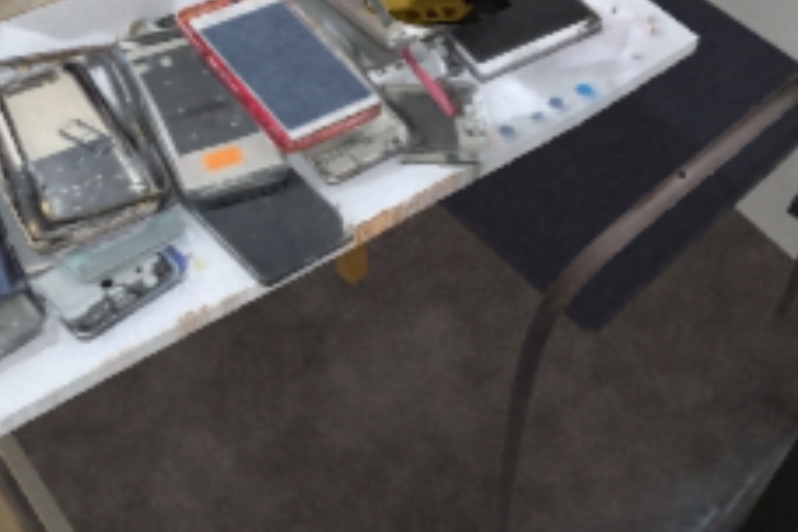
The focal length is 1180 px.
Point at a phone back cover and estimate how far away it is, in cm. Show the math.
Position in the image: (57, 113)
Opposite edges: (29, 157), (115, 121)
Span in pixels = sqrt((115 - 29)^2 + (157 - 121)^2) = 93 px
Actual span ≈ 5.9 cm
Depth = focal length * actual span / span in pixels = 1180 * 5.9 / 93 = 74.9 cm
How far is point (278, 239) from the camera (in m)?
0.743
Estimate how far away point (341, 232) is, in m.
0.752
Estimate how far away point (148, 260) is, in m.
0.722
